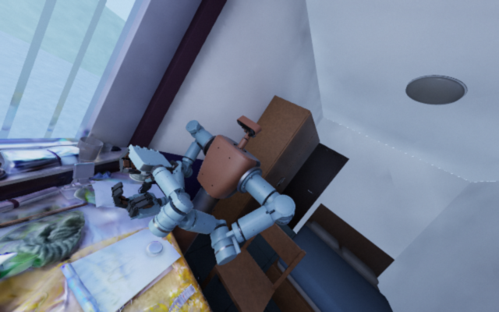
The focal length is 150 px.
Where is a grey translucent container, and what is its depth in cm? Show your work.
Position in the image: (88, 146)
Opposite edges: (83, 160), (92, 138)
Apparent size = √((92 - 83)² + (160 - 138)²) = 24 px
True size ≈ 12.1 cm
Depth = focal length · true size / apparent size = 150 · 12.1 / 24 = 75.6 cm
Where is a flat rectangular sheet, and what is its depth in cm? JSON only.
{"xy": [107, 267], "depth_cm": 50.0}
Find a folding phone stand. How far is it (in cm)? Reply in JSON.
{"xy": [86, 168], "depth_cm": 63.1}
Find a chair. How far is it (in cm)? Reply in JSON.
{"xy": [245, 291], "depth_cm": 105.0}
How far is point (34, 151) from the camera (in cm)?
55.2
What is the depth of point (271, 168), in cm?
167.2
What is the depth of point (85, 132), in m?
0.73
